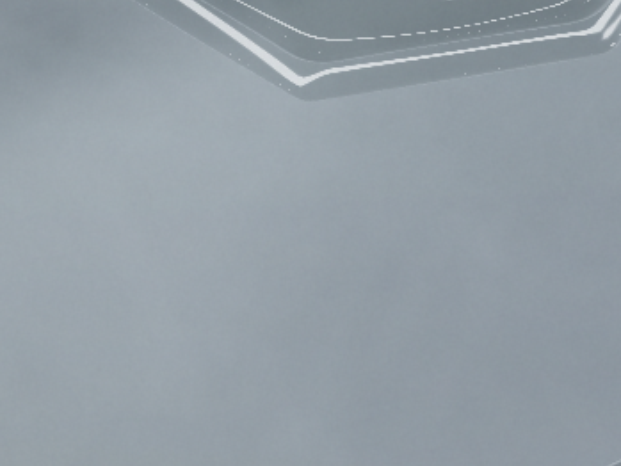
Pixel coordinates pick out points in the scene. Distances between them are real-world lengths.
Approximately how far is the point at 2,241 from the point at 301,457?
0.185 ft

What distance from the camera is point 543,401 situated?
0.21 metres

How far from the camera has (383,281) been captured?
22.4 centimetres

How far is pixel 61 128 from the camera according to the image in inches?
9.47

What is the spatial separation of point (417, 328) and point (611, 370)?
0.092 ft

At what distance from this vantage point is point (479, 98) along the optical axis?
0.24 m

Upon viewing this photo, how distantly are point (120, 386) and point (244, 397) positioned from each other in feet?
0.06

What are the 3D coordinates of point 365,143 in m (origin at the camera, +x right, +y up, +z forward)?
(0.008, 0.013, 0.234)

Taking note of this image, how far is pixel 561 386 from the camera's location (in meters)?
0.21

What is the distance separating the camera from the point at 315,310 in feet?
0.73

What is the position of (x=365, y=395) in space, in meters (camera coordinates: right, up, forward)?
(0.008, -0.023, 0.217)

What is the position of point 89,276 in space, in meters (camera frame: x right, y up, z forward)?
(-0.032, -0.006, 0.229)

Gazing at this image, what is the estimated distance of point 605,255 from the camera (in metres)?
0.22

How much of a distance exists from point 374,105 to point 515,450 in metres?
0.06

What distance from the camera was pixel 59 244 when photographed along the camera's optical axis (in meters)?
0.23

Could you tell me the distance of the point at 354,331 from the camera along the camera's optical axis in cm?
22.1
